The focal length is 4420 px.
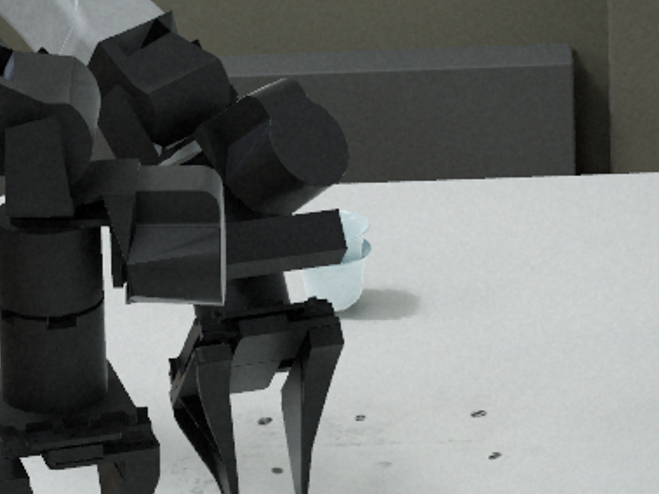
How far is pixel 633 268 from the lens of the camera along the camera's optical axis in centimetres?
312.5

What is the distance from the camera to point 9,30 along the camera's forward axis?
409.5cm

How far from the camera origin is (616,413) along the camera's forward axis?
290.6cm

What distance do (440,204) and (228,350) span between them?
713mm

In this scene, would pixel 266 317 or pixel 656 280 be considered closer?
pixel 266 317

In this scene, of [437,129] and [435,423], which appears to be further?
[437,129]

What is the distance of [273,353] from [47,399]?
0.958 ft

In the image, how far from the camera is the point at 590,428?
9.468ft

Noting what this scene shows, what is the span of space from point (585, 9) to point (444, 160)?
19.1 centimetres

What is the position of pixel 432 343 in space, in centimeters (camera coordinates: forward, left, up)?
(302.1, -7.0, -6.6)

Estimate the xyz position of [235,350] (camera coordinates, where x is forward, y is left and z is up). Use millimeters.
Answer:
(2579, 55, -60)

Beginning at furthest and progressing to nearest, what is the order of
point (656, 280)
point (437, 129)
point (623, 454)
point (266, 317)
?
1. point (437, 129)
2. point (656, 280)
3. point (623, 454)
4. point (266, 317)

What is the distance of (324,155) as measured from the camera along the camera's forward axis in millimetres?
2580

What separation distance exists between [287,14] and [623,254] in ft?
3.268

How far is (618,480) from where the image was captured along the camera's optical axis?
110.75 inches

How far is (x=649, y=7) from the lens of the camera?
406.4cm

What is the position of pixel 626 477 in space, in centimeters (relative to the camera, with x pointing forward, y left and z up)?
(281.7, -18.9, -14.7)

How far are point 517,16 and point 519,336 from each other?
1.098m

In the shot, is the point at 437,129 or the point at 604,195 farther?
the point at 437,129

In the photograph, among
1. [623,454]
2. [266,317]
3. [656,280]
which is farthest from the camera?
[656,280]

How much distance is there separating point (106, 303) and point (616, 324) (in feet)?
1.182

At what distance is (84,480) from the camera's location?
111.98 inches

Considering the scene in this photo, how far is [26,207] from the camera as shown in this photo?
2.278 m
